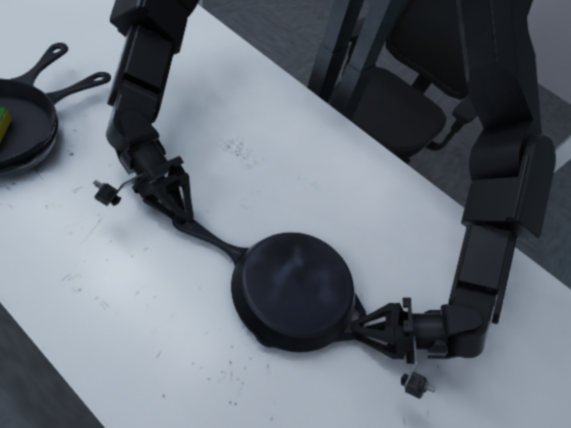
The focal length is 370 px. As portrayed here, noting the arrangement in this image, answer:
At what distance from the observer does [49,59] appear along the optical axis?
0.777m

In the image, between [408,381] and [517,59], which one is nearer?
[408,381]

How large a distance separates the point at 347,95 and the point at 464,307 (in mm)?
659

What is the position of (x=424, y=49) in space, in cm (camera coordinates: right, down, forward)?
(63.7, -74.9, 167.3)

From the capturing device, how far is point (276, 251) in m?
0.635

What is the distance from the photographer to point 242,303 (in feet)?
1.897

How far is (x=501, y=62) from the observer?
0.565 m

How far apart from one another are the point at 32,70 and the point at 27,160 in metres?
0.209

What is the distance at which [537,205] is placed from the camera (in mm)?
570

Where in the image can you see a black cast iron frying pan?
(275, 299)

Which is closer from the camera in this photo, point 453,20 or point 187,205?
point 187,205

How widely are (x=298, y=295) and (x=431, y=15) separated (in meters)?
1.544

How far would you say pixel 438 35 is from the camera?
1.617 metres

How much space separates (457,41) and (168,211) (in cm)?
151.2

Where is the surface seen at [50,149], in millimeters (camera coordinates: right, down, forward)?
(-434, -117, 710)

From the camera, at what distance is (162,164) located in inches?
24.19

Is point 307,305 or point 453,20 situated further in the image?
point 453,20

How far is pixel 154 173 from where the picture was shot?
603mm
